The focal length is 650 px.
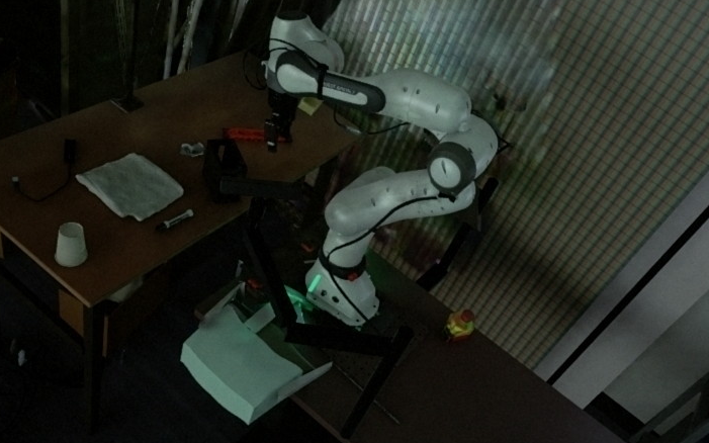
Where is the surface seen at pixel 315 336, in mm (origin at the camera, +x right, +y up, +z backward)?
(-78, -229, -1294)

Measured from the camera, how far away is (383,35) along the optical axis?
244.1cm

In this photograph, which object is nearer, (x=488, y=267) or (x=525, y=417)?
(x=525, y=417)

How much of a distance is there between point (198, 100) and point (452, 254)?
99.9cm

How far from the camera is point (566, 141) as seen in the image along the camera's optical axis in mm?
2199

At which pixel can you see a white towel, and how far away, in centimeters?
(123,179), 185.8 centimeters

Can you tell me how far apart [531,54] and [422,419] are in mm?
1221

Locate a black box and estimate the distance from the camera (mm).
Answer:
[210, 158], 1895 mm

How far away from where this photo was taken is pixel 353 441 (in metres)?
1.584

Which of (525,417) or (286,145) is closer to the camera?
(525,417)

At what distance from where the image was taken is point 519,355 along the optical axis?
2.714m

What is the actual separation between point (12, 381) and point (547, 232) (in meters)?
1.964

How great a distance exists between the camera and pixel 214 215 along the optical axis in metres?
1.882

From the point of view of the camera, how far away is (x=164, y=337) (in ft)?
8.367

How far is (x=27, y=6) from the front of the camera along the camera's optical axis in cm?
267.9

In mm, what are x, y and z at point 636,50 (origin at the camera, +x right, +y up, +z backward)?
(837, 507, -1951)

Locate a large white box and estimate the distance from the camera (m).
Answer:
[238,346], 1.559 m

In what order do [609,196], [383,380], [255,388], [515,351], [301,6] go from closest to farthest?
[383,380]
[255,388]
[609,196]
[301,6]
[515,351]

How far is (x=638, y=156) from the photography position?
2.075m

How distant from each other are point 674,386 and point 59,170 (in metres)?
2.434
